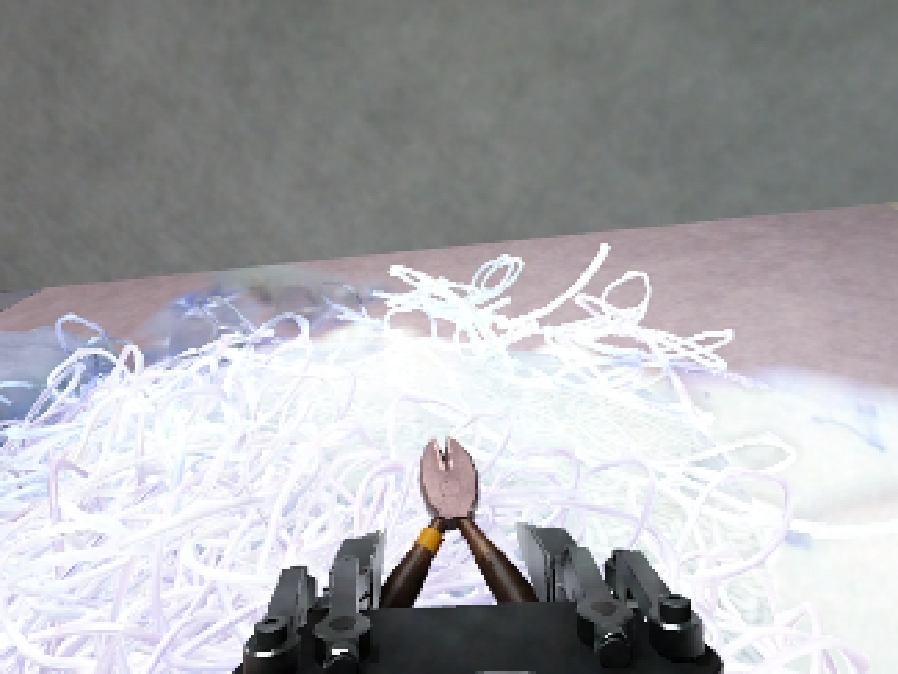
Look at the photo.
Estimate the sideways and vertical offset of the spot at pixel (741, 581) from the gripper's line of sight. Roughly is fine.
The alignment correction needed for the spot at pixel (741, 581) in the end effector's frame is 16 cm to the right and 5 cm down.
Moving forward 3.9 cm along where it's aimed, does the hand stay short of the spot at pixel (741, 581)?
yep
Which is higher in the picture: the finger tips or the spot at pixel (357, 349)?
In the picture, the spot at pixel (357, 349) appears higher than the finger tips.
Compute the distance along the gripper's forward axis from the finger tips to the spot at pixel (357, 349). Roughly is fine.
Moving straight along its axis, the tool tip reaches the level of the spot at pixel (357, 349) after 40 cm.
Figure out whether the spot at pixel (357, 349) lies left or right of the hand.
In this image, the spot at pixel (357, 349) sits on the gripper's left.
